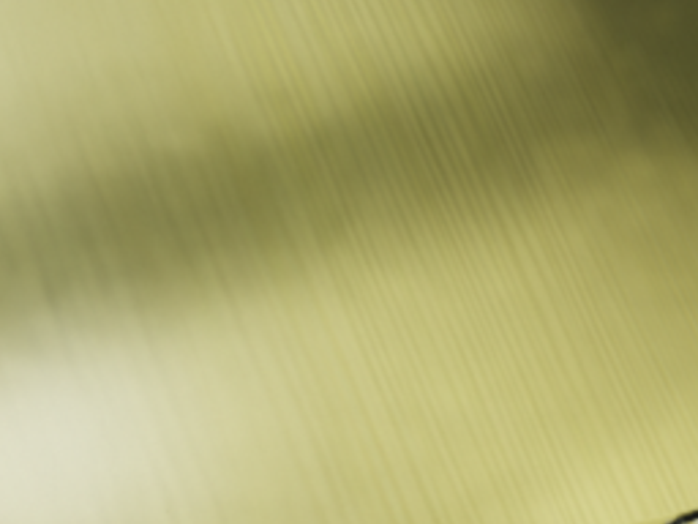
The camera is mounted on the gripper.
Prompt: What's the range from the camera to the point at (595, 121)?
1. 626 mm
2. 290 mm
Response: 2

Prompt: the point at (674, 427) vs the point at (279, 301), which is further away
1. the point at (674, 427)
2. the point at (279, 301)
Response: 1

Prompt: Quick one: the point at (663, 309) or the point at (355, 358), which is farther out from the camera?
1. the point at (663, 309)
2. the point at (355, 358)
Response: 1

Prompt: How far back from the lens is the point at (601, 244)?
1. 539 mm
2. 269 mm
Response: 2

Prompt: Could you check if the point at (644, 367) is closer to the camera than 600 mm?
1. Yes
2. No
Response: 1

Prompt: Length of the straight line joining the point at (595, 121) and the point at (355, 358)?
1. 270 mm
2. 189 mm
3. 132 mm
Response: 3

Prompt: How far off is the point at (601, 244) from the point at (674, 427)?
1. 62 mm
2. 87 mm
Response: 1

